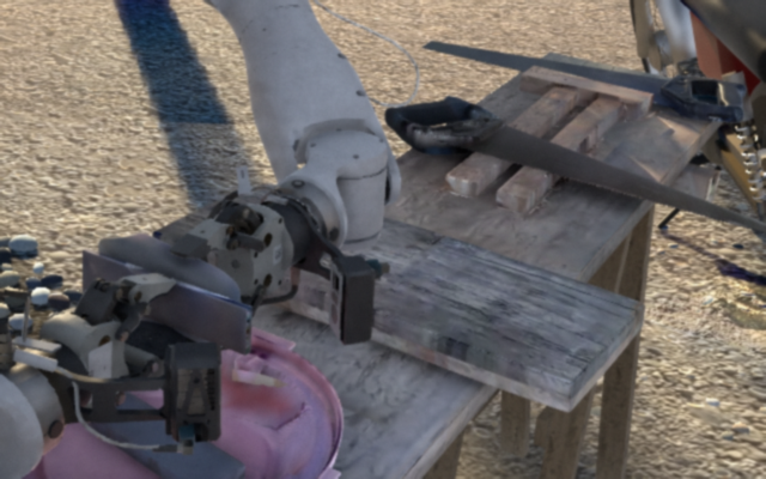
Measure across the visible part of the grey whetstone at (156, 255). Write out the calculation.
Physical size: about 11.0 cm
Edges: (108, 238), (235, 283)
Size in pixels = sqrt((235 - 108)^2 + (283 - 238)^2) = 135 px
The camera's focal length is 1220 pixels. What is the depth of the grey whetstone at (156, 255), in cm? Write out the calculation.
Depth = focal length * physical size / size in pixels = 1220 * 11.0 / 135 = 99.4 cm
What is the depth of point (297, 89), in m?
1.153
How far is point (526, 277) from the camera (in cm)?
128.1
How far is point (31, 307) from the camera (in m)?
2.656
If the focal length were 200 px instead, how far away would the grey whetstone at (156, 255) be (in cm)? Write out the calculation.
Depth = focal length * physical size / size in pixels = 200 * 11.0 / 135 = 16.3 cm
